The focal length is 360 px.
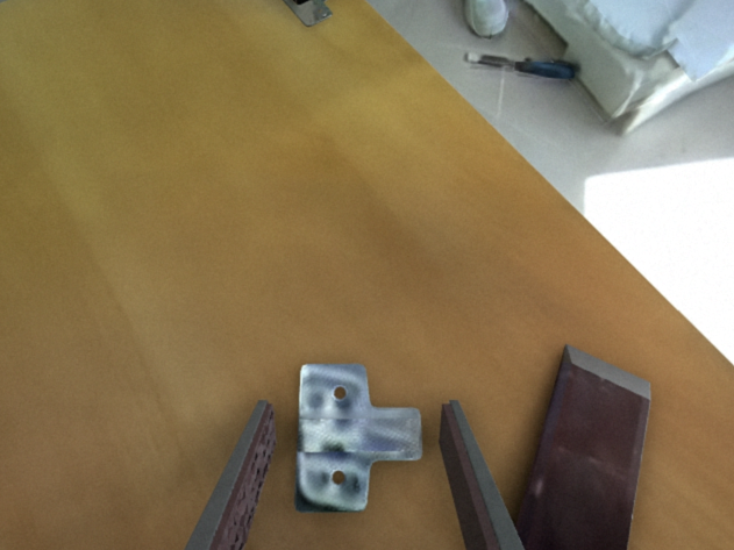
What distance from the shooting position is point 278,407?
0.15m

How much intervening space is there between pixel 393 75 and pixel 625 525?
0.768 ft

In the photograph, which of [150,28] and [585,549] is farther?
[150,28]

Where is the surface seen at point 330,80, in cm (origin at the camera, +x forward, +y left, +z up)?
(20.4, 2.1, 11.1)

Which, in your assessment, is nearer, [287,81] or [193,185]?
[193,185]

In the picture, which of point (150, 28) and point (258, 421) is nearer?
point (258, 421)

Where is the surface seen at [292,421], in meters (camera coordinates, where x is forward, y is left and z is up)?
(0.149, 0.031, -0.062)

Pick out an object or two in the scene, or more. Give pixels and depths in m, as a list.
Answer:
- hinge mounting plate (344,430): 0.143 m
- chisel (534,69): 0.800 m

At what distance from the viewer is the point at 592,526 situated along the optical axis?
12.9 centimetres

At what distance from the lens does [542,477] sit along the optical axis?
13.5 centimetres

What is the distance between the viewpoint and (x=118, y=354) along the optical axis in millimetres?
156

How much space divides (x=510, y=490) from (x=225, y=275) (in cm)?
15.3

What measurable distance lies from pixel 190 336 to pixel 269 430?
60 millimetres

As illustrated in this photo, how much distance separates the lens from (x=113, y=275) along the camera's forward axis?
6.57 inches

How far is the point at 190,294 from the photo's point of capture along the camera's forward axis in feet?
0.54

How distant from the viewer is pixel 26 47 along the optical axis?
20.8 centimetres

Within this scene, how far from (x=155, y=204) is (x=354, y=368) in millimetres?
129

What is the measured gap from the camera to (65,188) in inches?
7.10
